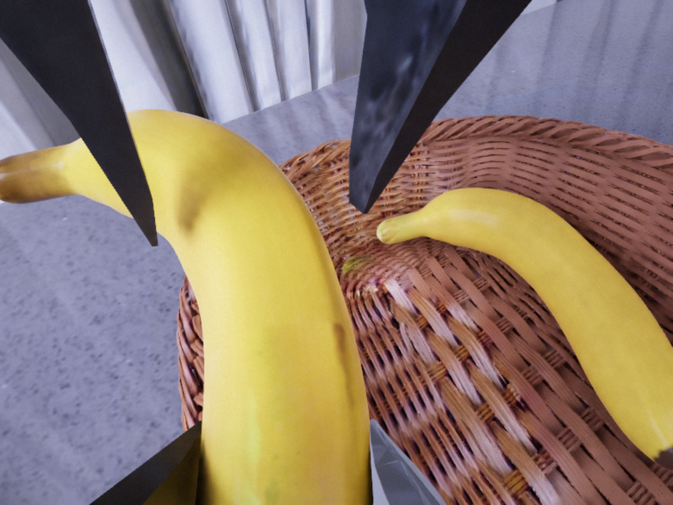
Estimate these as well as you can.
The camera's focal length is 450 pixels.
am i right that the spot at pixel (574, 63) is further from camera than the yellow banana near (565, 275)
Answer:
Yes
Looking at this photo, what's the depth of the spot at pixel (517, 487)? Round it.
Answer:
Looks like 19cm.
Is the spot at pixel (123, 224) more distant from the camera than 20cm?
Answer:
Yes
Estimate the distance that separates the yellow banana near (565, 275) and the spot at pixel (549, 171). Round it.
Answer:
approx 10cm
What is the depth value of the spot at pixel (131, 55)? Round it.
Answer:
Looks like 48cm.
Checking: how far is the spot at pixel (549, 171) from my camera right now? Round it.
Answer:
The depth is 30cm.
